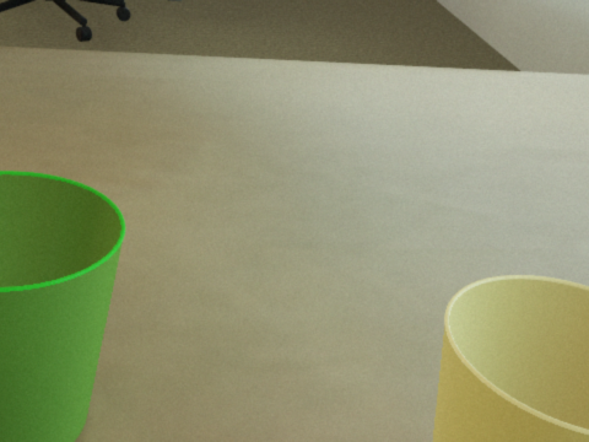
If I'm looking through this camera, how far away is the spot at (x=106, y=65)? Roughly is fine. Say it as you would aloud. -> Sixty-five centimetres
When you look at this picture and think about how far things are from the camera, which would you say is nearer, the spot at (x=481, y=252) or the spot at (x=428, y=330)? -> The spot at (x=428, y=330)
So how far is the spot at (x=146, y=197) from the spot at (x=428, y=330)? Roughly is fine. Say it as you would aloud. -> Eighteen centimetres
Is the spot at (x=496, y=87) at a shallower depth than the spot at (x=146, y=197)? (Y/N) -> N
